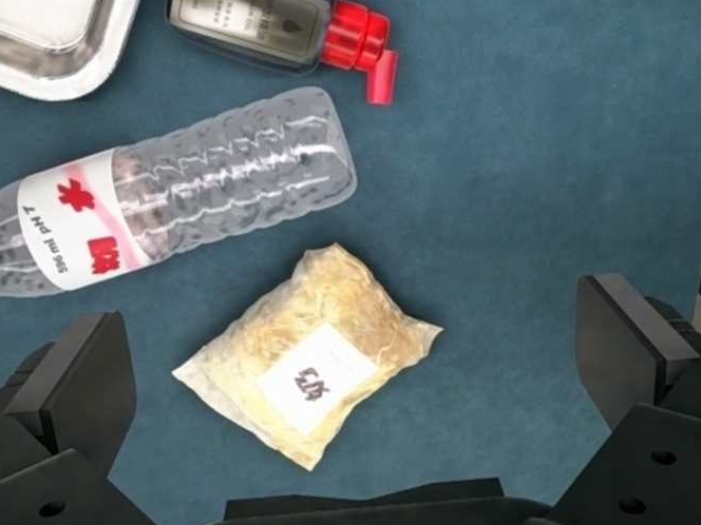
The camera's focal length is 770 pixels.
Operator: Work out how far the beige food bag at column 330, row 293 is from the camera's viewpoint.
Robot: 414 mm
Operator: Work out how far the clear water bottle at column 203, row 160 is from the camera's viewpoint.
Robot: 359 mm
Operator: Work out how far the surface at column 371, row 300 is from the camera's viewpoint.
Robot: 425 mm
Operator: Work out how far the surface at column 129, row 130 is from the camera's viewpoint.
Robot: 408 mm
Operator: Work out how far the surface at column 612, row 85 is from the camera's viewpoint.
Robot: 408 mm
